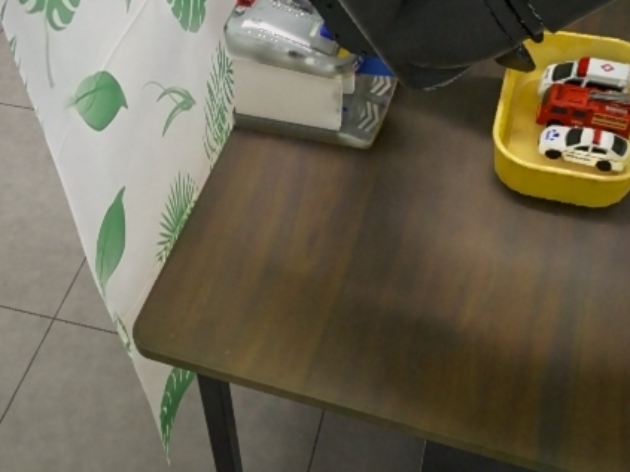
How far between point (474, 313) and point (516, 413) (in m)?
0.115

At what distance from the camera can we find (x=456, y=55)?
0.610 metres

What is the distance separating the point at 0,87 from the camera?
2.287m

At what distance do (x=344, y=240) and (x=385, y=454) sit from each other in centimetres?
75.1

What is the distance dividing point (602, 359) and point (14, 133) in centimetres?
170.1

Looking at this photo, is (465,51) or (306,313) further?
(306,313)

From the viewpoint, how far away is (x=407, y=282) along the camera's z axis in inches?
37.69

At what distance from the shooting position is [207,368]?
35.02 inches

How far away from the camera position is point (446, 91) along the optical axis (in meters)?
1.151

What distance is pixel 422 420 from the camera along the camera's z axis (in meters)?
0.855

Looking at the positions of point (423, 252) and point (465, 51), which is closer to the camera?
point (465, 51)

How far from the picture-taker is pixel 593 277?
961mm

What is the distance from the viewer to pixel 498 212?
1020mm

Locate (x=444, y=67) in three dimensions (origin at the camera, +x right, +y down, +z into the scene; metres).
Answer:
(0.095, -0.125, 0.644)

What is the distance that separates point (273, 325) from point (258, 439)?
779mm

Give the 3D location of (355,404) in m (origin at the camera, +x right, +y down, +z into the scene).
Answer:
(0.038, 0.163, 0.865)

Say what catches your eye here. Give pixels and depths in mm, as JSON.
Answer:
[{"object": "white police car", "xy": [611, 149], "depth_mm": 1033}]
